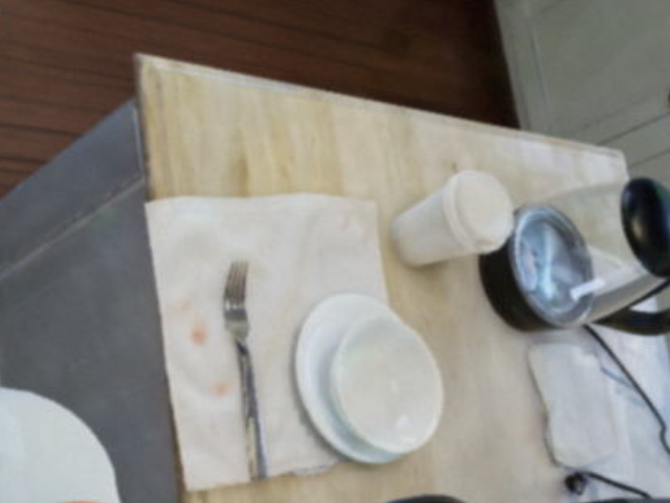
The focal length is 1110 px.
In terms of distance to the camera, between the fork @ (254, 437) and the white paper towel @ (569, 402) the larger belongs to the white paper towel.
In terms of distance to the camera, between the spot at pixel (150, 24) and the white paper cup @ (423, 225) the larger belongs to the spot at pixel (150, 24).
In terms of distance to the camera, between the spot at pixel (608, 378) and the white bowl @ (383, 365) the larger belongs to the spot at pixel (608, 378).
